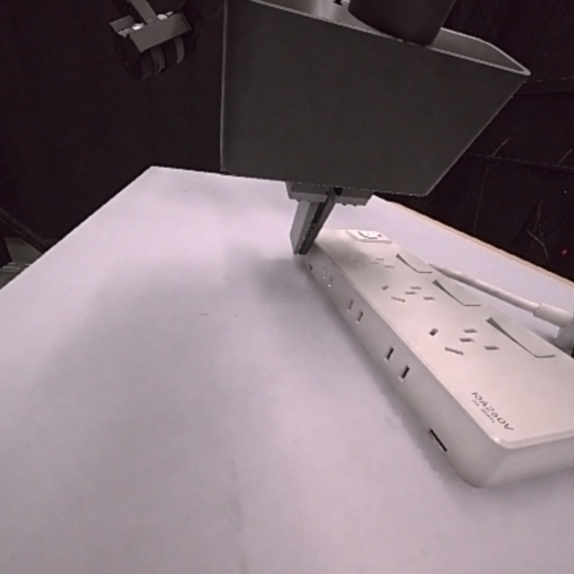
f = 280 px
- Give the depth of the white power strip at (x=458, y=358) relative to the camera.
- 12.8 centimetres
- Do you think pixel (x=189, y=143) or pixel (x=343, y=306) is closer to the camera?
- Pixel (x=343, y=306)
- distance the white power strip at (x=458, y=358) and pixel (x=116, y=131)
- 165.7 centimetres
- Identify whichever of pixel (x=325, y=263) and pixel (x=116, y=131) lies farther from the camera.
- Pixel (x=116, y=131)
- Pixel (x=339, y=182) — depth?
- 17.2 centimetres
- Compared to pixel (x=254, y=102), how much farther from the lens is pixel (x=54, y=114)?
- 111.3 centimetres
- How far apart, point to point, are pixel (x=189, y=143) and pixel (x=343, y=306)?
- 144.1 centimetres
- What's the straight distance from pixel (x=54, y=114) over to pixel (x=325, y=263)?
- 169.4 centimetres
